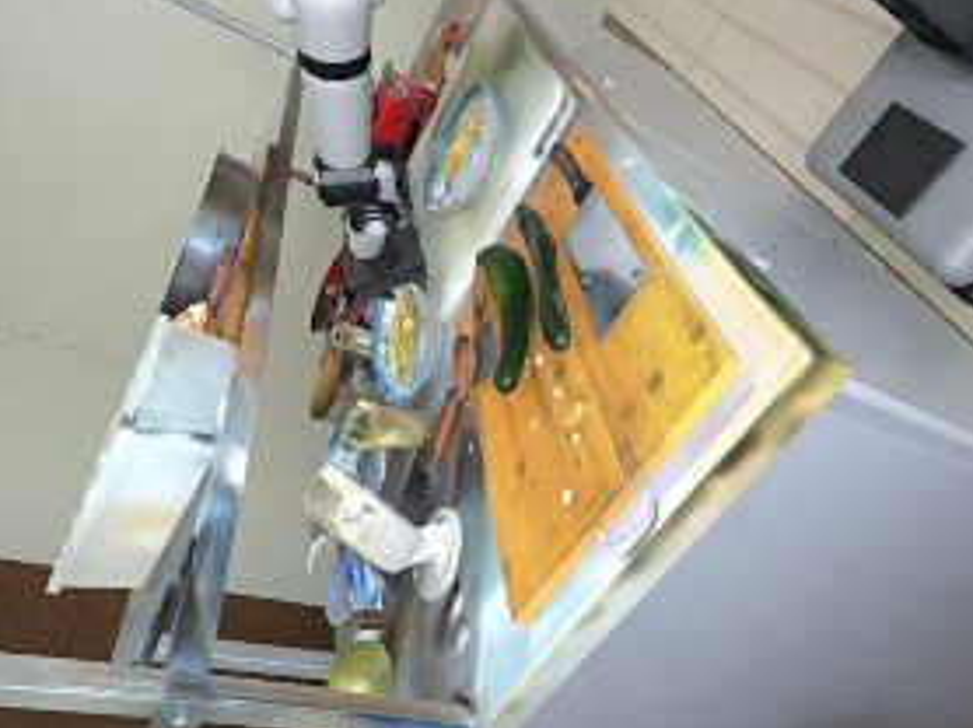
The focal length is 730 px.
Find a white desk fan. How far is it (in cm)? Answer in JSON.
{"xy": [369, 540], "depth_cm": 77.5}
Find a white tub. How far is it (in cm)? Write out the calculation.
Position in the image: (138, 477)
Edges: (102, 587), (206, 335)
Size in pixels = sqrt((206 - 102)^2 + (587 - 335)^2) = 273 px
Real size ≈ 31.4 cm
Depth = focal length * real size / size in pixels = 730 * 31.4 / 273 = 84.0 cm
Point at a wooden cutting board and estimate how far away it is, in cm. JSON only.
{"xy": [603, 456], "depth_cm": 65.4}
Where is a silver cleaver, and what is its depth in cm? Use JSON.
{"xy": [603, 257], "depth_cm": 75.5}
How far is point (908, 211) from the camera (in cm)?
121.5
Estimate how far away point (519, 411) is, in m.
0.818
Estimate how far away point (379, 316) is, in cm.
120.3
